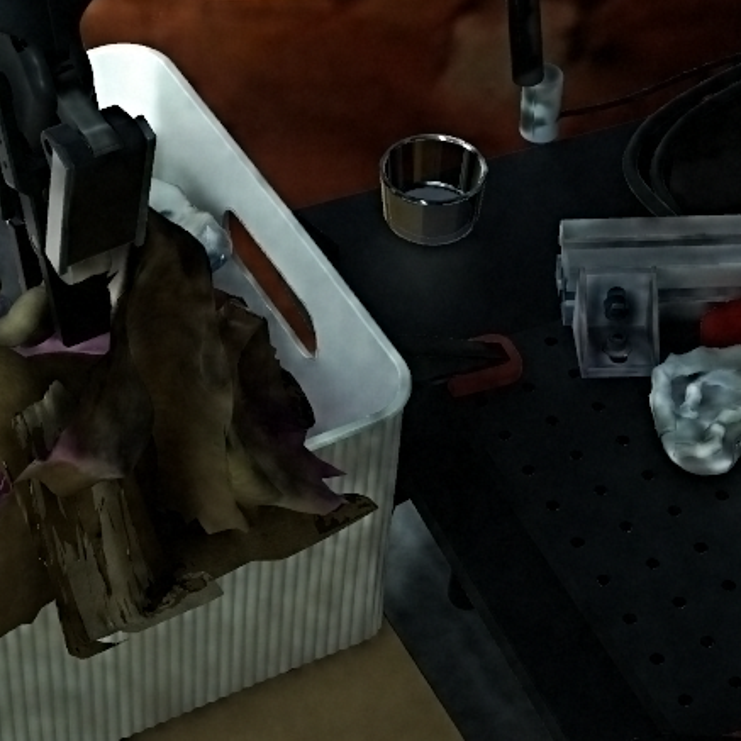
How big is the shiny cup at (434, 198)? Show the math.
Physical size ≈ 6.3 cm
Edge pixels: (434, 133), (434, 245)
Apparent size = 245 - 133 = 112 px
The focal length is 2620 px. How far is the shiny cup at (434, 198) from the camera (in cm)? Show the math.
Depth = focal length * physical size / apparent size = 2620 * 6.3 / 112 = 147.4 cm
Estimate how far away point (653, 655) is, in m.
1.167
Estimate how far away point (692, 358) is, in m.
1.282
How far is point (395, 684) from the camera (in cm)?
119.0
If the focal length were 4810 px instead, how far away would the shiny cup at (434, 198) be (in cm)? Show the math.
Depth = focal length * physical size / apparent size = 4810 * 6.3 / 112 = 270.6 cm
